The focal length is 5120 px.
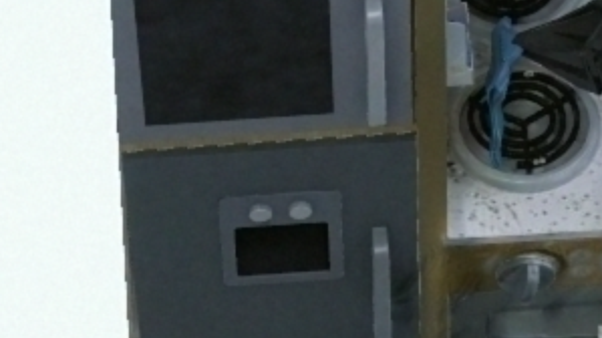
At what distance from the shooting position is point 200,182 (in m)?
4.44

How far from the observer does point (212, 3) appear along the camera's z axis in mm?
4225

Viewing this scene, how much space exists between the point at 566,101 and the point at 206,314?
14.85 inches

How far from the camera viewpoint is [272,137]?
440.2 centimetres

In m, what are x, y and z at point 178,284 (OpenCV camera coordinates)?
(-0.110, 0.103, 4.575)

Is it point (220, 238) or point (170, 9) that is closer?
point (170, 9)

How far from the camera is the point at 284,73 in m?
4.32

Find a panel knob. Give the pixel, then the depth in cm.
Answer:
[538, 276], 456.4 cm

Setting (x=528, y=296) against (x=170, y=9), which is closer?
(x=170, y=9)

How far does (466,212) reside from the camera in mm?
4553

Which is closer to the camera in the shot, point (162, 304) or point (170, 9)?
point (170, 9)

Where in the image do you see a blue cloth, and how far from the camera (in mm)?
[504, 51], 4486 mm

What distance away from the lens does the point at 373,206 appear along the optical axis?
176.78 inches

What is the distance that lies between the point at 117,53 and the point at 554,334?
1.896 feet

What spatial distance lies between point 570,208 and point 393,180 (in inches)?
7.36

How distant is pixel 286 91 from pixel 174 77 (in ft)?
0.33

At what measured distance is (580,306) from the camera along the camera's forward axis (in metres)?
4.65

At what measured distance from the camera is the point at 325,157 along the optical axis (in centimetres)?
442.3

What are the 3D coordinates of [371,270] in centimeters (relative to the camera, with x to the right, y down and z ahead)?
(6.3, 9.1, 457.6)

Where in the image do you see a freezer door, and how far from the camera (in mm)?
(194, 77), 4311 mm
